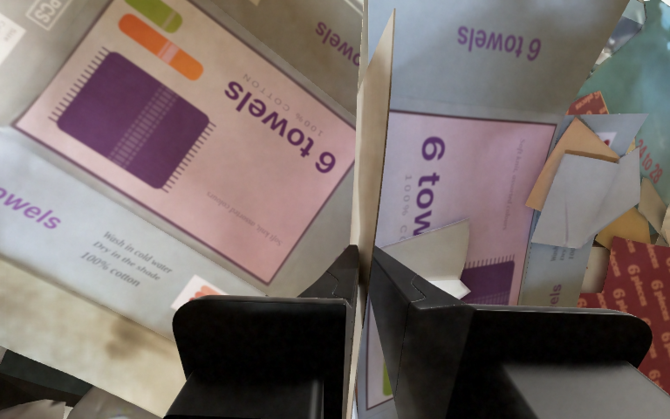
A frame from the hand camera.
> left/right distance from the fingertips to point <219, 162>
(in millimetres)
left: 133 mm
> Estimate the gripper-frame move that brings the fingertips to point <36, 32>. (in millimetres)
left: 276 mm, up: 140 mm, forward: 128 mm
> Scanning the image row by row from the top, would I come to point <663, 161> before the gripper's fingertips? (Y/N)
Y
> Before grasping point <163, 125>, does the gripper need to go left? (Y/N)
Y
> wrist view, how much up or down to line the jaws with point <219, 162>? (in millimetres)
up: 29 mm
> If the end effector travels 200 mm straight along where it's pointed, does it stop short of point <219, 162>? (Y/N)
N
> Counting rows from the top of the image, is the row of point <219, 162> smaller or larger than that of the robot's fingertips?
smaller
